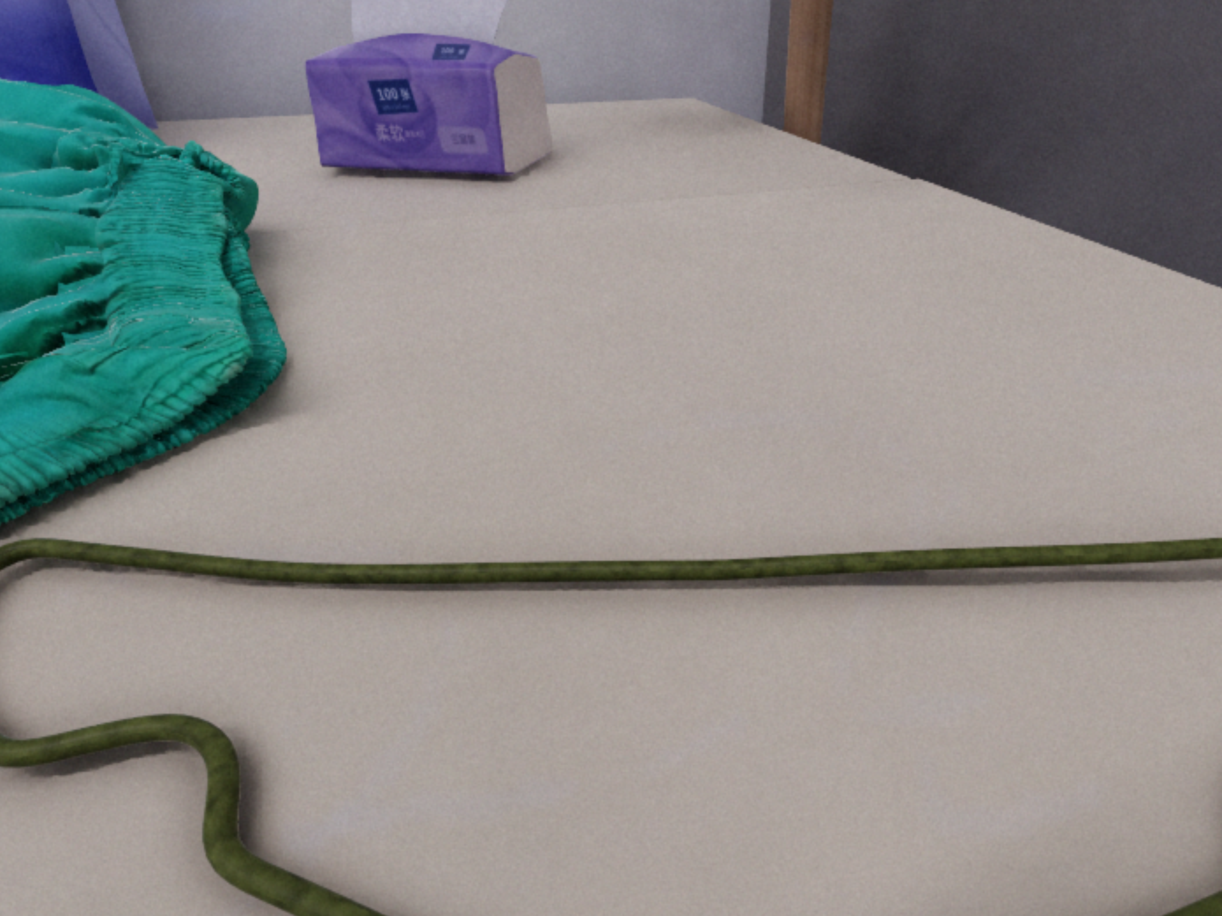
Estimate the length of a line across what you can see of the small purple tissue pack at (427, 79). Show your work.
Physical size ≈ 13.8 cm
Opposite edges: (309, 95), (539, 64)
Size in the image = √((539 − 309)² + (95 − 64)²) = 232 px
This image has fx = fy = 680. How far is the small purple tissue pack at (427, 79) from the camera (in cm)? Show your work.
Distance = focal length × physical size / size in the image = 680 × 13.8 / 232 = 40.4 cm
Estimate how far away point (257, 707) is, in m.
0.115
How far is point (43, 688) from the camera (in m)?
0.119
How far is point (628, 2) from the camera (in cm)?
64.7
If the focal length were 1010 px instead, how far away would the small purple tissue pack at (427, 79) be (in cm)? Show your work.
Distance = focal length × physical size / size in the image = 1010 × 13.8 / 232 = 60.1 cm
